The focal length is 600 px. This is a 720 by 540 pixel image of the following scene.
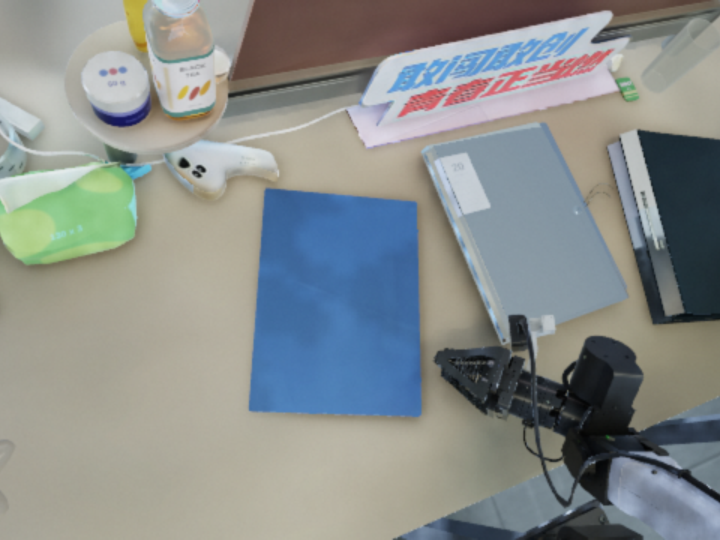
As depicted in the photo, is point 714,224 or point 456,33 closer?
point 456,33

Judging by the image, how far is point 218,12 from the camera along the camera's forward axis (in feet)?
3.083

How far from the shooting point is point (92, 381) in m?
0.730

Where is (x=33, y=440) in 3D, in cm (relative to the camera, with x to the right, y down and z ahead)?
(-37.9, 19.8, 69.7)

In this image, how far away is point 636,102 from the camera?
1.065 metres

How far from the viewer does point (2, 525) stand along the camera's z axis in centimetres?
66.4

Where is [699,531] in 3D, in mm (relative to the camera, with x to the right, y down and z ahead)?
(283, 218, 496)

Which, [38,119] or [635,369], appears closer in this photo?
[635,369]

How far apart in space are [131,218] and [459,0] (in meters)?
0.501

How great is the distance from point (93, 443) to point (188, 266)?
0.803 feet

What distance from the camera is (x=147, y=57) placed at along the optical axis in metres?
0.719

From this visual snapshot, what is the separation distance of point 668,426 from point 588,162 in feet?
2.100

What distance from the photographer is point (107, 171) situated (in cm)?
74.8

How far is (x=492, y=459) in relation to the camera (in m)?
0.803

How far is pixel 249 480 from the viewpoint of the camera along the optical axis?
732 millimetres

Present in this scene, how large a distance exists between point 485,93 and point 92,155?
0.594 m

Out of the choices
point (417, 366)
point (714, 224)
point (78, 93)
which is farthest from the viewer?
point (714, 224)
